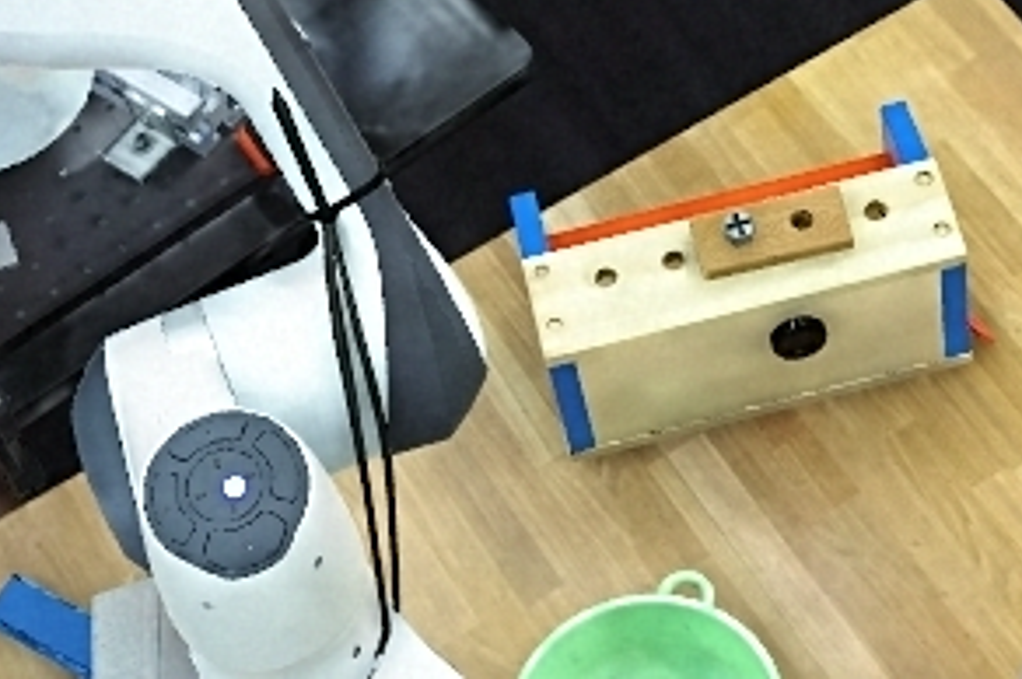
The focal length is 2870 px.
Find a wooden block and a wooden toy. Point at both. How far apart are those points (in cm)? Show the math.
Wooden block: pixel (775, 225), depth ≈ 165.2 cm
Wooden toy: pixel (771, 344), depth ≈ 165.6 cm
Difference across the image ≈ 6.9 cm
Depth difference = 165.6 - 165.2 = 0.4 cm
Distance = √(difference across the image² + depth difference²) = √(6.9² + 0.4²) = 6.9 cm
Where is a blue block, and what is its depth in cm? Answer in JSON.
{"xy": [19, 596], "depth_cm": 168.8}
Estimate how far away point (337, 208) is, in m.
1.262
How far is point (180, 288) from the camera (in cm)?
181.3
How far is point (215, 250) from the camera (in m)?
1.828
